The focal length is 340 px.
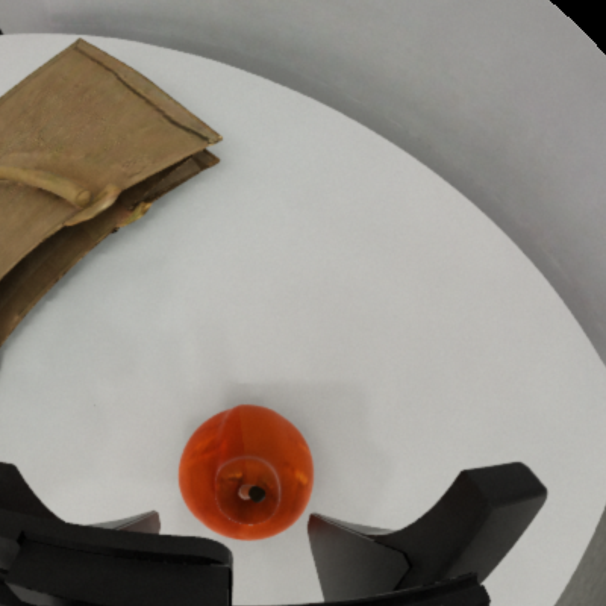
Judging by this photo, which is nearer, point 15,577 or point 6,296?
point 15,577

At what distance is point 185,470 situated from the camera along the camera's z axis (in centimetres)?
15.5

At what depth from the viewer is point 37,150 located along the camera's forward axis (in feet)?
0.69

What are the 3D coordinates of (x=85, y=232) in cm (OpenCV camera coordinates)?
(-17.0, -6.6, 23.0)

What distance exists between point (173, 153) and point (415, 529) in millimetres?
268

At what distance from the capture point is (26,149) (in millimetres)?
211

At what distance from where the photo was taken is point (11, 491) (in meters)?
0.03

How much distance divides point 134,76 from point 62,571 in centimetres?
36.1

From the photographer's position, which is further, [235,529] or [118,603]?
[235,529]

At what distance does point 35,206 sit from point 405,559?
11.44 inches

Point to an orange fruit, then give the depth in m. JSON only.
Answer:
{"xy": [268, 473], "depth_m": 0.135}

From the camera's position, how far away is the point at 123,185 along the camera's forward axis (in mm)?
208

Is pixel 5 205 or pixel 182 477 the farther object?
pixel 5 205

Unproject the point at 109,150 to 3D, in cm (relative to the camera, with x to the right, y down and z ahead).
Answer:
(-14.3, -13.0, 22.0)

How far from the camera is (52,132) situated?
219mm

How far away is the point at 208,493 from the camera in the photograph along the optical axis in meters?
0.14

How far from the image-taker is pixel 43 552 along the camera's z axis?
2.4cm

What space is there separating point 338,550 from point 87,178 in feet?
0.91
